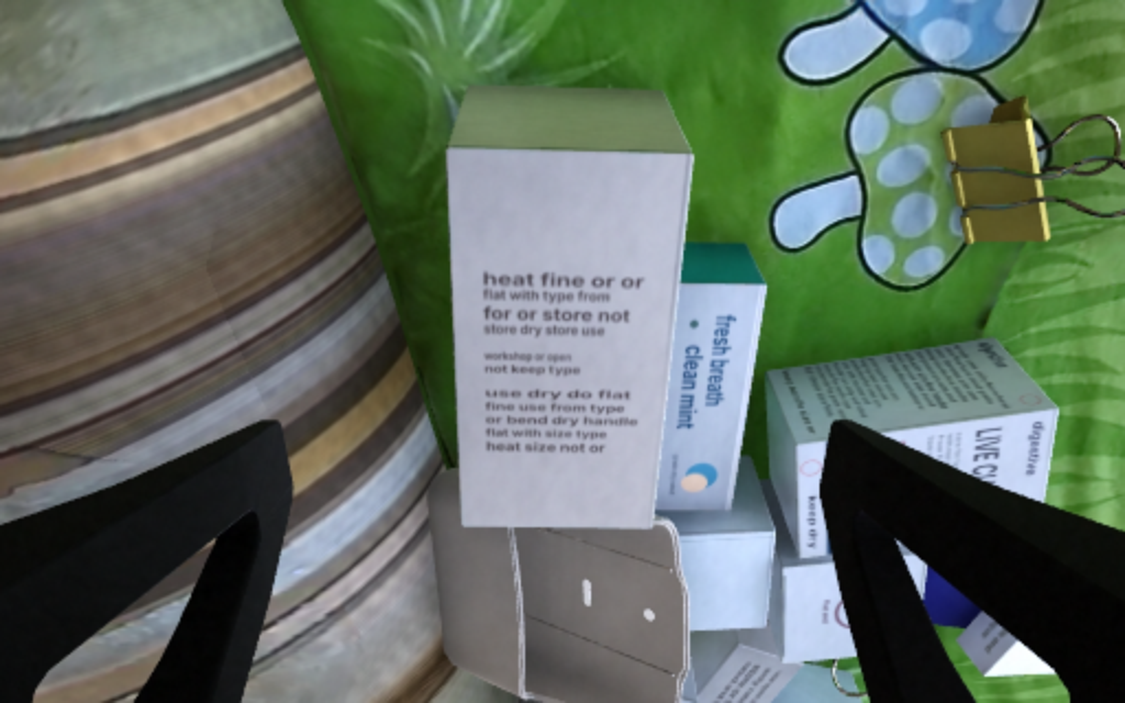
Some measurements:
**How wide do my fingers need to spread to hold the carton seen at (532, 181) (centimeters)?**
4.8 cm.

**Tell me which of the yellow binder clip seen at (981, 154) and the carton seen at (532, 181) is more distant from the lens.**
The yellow binder clip.

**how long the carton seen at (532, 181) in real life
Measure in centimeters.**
10.5 cm.

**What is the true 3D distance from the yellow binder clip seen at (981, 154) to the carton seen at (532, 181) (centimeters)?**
11.9 cm.

